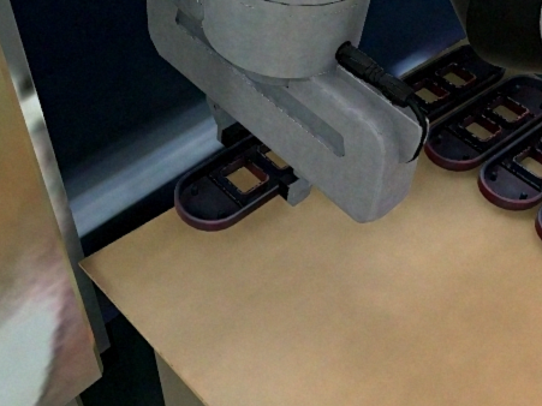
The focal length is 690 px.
Looking through the camera, the surface at <274, 369> is about 40.9 centimetres away.
Between the surface at <337, 342> and the surface at <274, 369>, the distance is 4.2 centimetres.
Judging by eye, the surface at <337, 342> is 42.1 centimetres from the camera.
In this photo, of the surface at <214, 24> and the surface at <250, 362>, the more distant one is the surface at <250, 362>.
The vector from the surface at <214, 24> to the surface at <250, 362> has a length of 19.5 centimetres.
Seen from the camera, the surface at <492, 344> lies at a depth of 42.3 centimetres.
The estimated depth of the surface at <103, 285> from the camera is 44.6 centimetres.
From where the picture was taken, the surface at <16, 148> is about 31.7 centimetres away.
